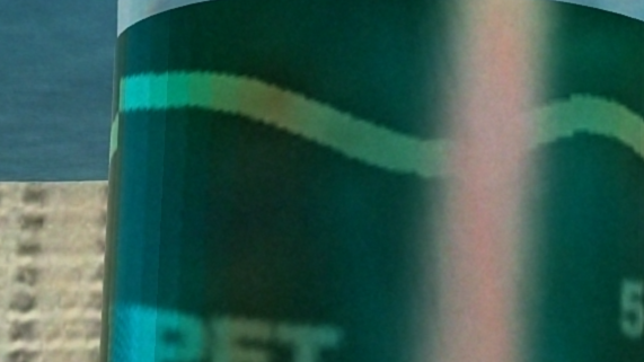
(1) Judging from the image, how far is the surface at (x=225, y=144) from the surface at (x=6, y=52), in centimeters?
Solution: 28.9 cm.
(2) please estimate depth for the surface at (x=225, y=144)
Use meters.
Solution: 0.118 m.
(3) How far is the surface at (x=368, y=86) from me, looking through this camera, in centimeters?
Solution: 11.3 cm.
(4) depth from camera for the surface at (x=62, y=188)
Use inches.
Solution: 23.0 in.
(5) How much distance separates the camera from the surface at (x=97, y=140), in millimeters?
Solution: 487 mm.
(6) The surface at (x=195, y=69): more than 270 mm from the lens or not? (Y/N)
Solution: N.
